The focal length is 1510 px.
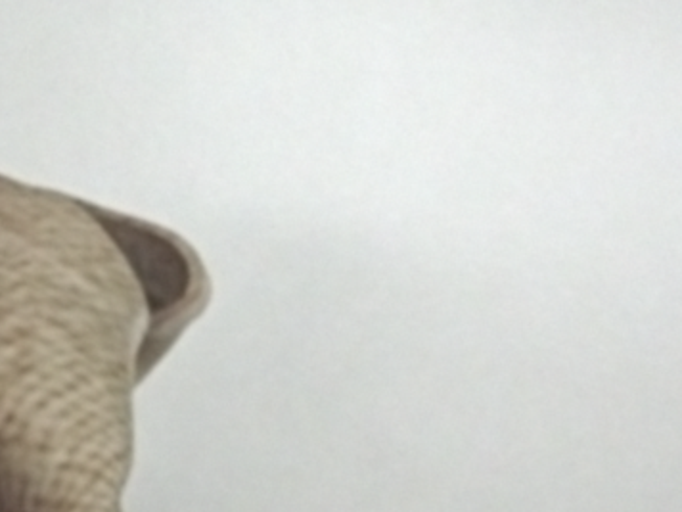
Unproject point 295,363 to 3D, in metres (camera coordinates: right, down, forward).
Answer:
(-0.014, 0.033, 0.464)

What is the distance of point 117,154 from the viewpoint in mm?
480

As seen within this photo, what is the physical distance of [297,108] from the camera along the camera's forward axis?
50.7 centimetres

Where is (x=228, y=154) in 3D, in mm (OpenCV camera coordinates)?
(-37, -33, 491)

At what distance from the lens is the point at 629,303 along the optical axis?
50.8 centimetres

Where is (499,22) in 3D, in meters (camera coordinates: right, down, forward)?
(0.057, -0.084, 0.549)

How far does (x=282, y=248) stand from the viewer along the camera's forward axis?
1.578 ft

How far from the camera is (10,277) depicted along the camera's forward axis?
0.27m

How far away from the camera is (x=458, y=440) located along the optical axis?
0.47m

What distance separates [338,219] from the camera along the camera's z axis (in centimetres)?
49.2

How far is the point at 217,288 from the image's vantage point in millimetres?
468

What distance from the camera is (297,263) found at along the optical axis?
1.575ft
